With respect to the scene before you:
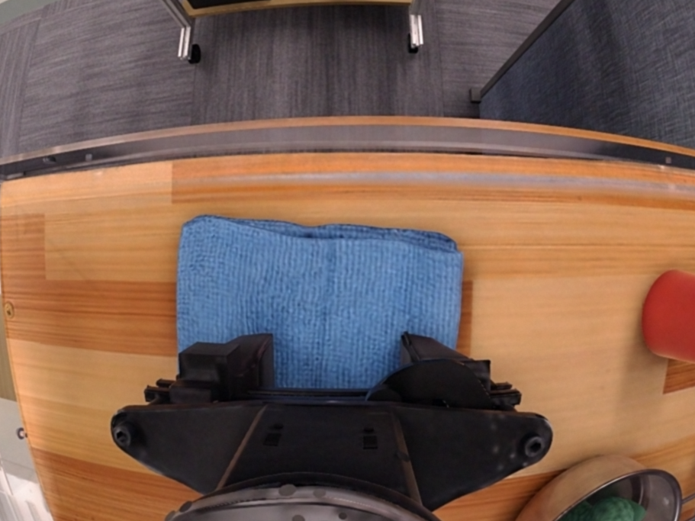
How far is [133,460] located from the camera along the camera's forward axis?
0.155 meters

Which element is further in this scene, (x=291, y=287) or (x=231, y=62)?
(x=231, y=62)

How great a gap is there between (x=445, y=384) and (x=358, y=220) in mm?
78

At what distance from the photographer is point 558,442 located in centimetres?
15.3

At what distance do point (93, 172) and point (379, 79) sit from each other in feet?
2.247

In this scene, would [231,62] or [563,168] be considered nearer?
[563,168]

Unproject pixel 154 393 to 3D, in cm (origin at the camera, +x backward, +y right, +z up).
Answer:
(-9.4, -5.1, -3.5)

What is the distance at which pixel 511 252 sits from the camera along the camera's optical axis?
0.149 meters

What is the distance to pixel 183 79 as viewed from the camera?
734 millimetres

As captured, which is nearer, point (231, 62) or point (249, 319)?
point (249, 319)

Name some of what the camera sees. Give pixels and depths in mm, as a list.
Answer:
- red cup (669, 329): 131 mm

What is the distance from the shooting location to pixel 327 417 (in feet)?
0.236

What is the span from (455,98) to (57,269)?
74.8 centimetres

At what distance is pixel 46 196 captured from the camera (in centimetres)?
14.9

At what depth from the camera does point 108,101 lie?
0.736 metres

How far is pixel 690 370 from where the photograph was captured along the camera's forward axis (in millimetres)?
151

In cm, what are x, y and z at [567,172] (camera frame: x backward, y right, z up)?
(-14.7, 9.1, 3.6)

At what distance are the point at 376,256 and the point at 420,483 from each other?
8.1 centimetres
